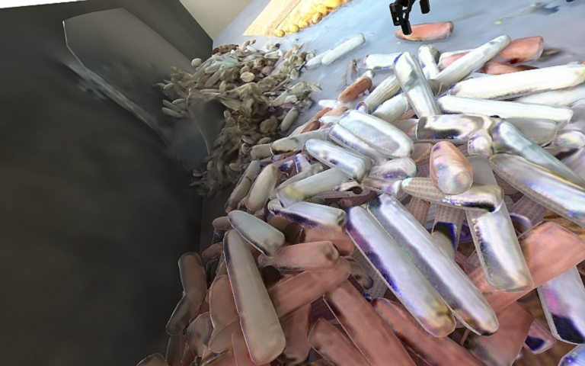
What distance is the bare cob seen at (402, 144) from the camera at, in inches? Measured from the camera, the bare cob seen at (402, 144) is 13.2 in away.
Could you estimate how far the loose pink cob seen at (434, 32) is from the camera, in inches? The camera is separated from the loose pink cob seen at (434, 32) by 25.8 in.
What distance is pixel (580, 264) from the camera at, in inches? Pixel (580, 264) has a depth from the camera of 10.6 in.
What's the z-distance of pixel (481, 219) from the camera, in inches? The depth of pixel (481, 219) is 10.1 in.
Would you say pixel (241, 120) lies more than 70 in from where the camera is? No
